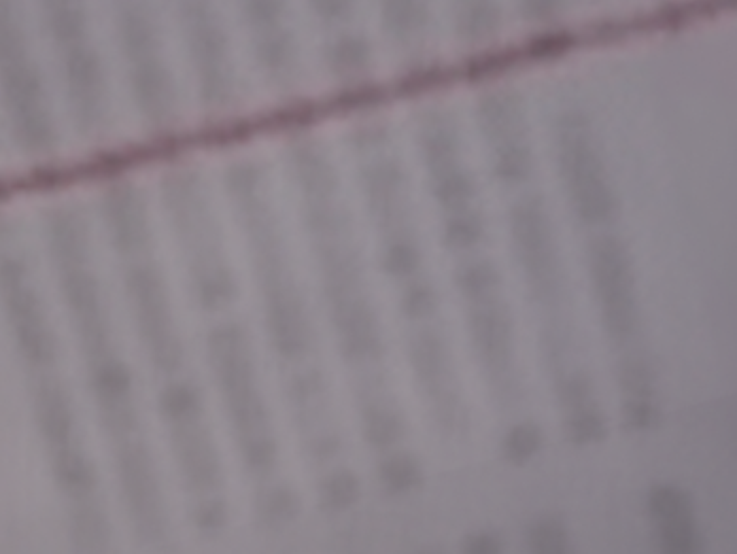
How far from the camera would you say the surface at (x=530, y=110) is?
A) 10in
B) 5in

B)

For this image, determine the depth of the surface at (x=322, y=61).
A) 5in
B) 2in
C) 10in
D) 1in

A)

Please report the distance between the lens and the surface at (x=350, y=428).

5in.

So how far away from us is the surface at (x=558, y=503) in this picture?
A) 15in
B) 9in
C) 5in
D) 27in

C)

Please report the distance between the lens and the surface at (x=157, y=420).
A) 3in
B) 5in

B)

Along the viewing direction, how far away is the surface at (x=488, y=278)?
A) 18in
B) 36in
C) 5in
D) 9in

C)

